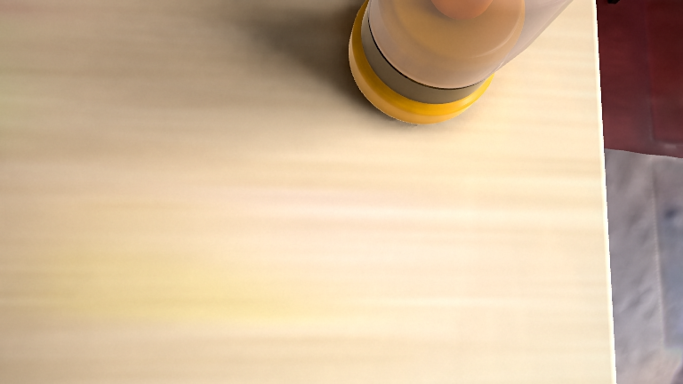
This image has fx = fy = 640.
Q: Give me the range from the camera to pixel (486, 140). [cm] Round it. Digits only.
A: 22
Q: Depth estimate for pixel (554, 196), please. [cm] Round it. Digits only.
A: 22
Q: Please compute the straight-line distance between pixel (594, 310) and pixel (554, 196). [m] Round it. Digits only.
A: 0.04
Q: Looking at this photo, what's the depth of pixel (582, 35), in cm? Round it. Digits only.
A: 24
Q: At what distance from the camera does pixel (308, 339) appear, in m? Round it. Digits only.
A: 0.20
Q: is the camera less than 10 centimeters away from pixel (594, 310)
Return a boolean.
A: False
